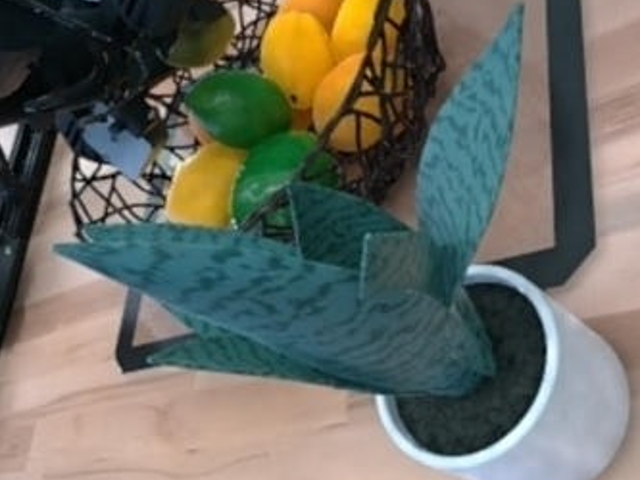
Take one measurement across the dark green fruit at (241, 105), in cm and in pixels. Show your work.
Physical size ≈ 5.9 cm
Endpoints: (201, 126), (281, 86)
Apparent size = √((281 − 201)² + (126 − 86)²) = 89 px
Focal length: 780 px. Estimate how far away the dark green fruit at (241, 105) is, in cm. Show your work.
Distance from the camera = focal length × physical size / apparent size = 780 × 5.9 / 89 = 51.7 cm
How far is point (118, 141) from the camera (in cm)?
46.5
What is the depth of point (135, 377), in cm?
63.9
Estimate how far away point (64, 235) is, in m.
0.821
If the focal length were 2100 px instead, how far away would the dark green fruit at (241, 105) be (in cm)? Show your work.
Distance from the camera = focal length × physical size / apparent size = 2100 × 5.9 / 89 = 139.2 cm
